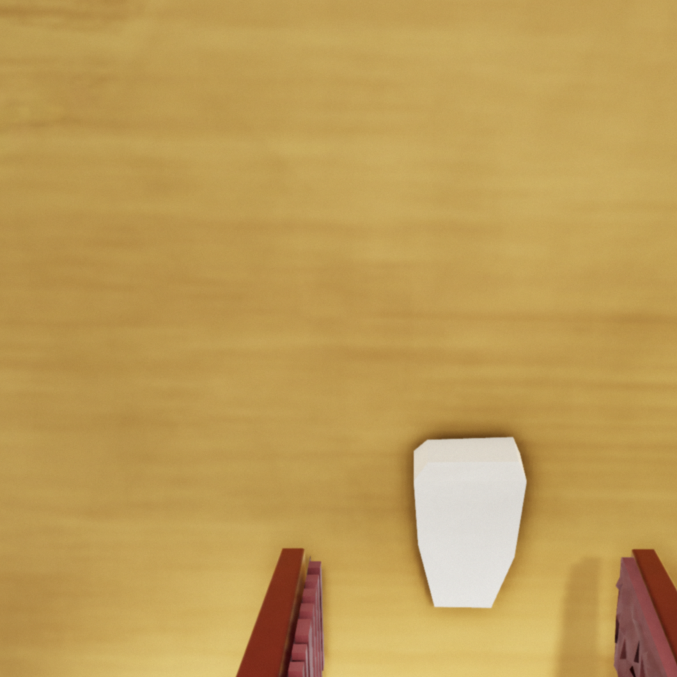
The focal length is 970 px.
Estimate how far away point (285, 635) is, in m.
0.141
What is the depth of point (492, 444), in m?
0.189
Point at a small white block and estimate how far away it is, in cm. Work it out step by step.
Location: (475, 556)
Edge pixels: (470, 438), (470, 607)
Apparent size = 607 − 438 = 169 px
Actual size ≈ 3.3 cm
Distance = focal length × actual size / apparent size = 970 × 3.3 / 169 = 18.9 cm
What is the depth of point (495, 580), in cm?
18.7
